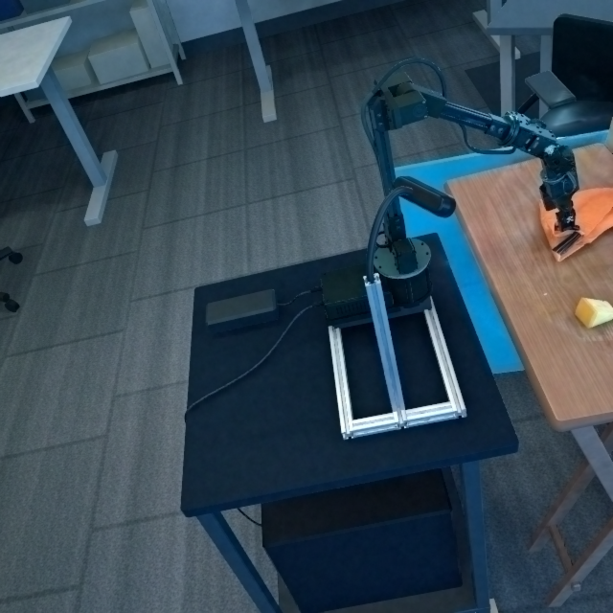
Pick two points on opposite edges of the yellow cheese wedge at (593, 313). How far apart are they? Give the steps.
True size ~ 4.6 cm
Edge pixels: (592, 326), (596, 299)
Size in pixels = sqrt((596 - 592)**2 + (326 - 299)**2) = 27 px
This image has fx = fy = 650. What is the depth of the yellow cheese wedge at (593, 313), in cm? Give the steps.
Depth = focal length * true size / size in pixels = 650 * 4.6 / 27 = 110.7 cm
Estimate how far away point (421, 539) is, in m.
1.250
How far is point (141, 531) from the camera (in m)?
1.859
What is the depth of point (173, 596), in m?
1.698
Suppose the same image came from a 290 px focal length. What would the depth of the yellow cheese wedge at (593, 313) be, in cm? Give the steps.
Depth = focal length * true size / size in pixels = 290 * 4.6 / 27 = 49.4 cm
